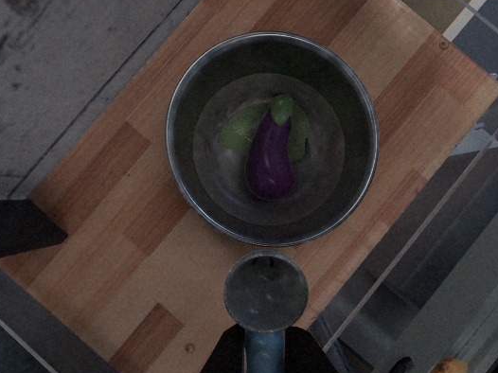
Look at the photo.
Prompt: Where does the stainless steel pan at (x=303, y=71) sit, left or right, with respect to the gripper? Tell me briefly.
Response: I'd say right.

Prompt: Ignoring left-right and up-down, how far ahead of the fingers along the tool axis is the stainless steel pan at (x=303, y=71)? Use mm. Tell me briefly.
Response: 29 mm.

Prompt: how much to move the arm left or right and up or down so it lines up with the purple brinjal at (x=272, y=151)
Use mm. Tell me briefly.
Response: Shift it 6 mm to the right and 105 mm up.

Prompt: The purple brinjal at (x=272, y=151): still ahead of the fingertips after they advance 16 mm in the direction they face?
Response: yes

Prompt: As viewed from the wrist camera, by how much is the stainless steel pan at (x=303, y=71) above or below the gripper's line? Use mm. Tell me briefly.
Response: You need 156 mm up.

